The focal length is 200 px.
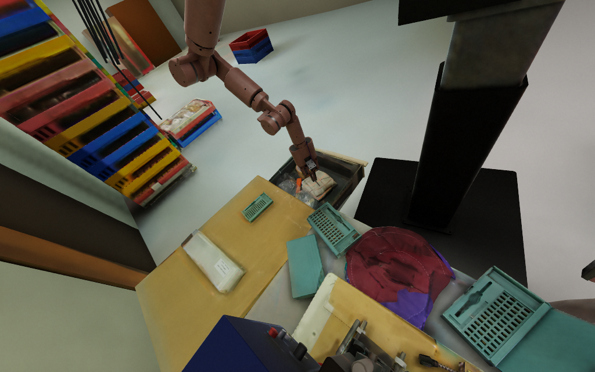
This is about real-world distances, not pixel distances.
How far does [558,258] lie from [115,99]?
2895 millimetres

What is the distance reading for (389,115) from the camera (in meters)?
1.771

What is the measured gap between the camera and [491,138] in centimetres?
43.3

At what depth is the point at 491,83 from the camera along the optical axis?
0.367m

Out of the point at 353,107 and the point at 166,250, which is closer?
the point at 166,250

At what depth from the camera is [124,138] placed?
169.4 cm

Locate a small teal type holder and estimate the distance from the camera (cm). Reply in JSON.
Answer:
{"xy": [257, 210], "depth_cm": 74.4}

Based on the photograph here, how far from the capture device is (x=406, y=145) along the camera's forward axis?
4.944 ft

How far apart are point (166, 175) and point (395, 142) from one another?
2.208 m

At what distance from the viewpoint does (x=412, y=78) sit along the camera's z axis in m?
2.004

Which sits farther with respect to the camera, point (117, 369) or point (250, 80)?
point (117, 369)

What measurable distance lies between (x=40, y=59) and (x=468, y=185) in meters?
2.383

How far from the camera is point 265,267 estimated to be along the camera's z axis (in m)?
0.601

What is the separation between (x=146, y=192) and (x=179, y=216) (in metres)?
0.440

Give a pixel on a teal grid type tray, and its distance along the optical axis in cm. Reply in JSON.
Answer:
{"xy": [341, 247], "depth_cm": 41.6}

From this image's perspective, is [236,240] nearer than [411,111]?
Yes

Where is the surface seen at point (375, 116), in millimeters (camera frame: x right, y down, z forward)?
(730, -648, 1824)

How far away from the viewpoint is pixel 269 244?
64.9 cm

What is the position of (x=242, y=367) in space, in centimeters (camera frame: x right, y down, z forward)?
(-3.8, 12.2, 13.2)
